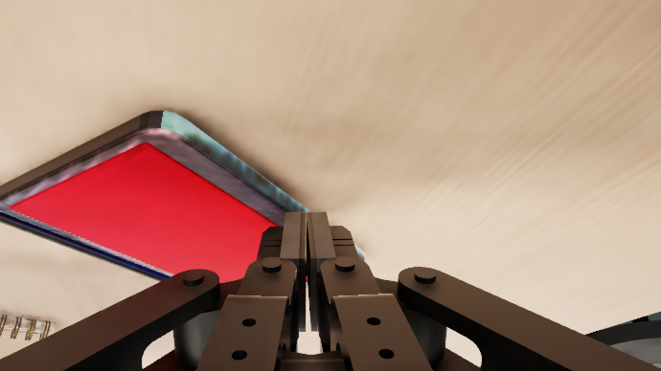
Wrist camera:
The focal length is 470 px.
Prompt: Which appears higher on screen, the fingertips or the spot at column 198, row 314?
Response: In the picture, the fingertips appear higher than the spot at column 198, row 314.

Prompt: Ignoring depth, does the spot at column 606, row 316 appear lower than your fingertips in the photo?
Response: Yes.

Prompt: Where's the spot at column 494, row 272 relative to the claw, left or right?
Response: I'm going with right.

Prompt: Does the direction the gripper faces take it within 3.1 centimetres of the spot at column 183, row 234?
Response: No

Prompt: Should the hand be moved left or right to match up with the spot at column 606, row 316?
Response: Pretty sure it's right.

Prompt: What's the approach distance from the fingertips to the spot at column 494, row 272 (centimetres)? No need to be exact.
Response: Roughly 7 centimetres.

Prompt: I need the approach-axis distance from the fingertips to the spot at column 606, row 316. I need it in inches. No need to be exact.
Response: Something like 5 inches.

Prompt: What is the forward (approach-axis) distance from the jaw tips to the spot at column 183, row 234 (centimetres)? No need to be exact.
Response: That'd be 2 centimetres.

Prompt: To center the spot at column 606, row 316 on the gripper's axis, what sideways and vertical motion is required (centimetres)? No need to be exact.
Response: Move the gripper 20 centimetres right and 11 centimetres down.

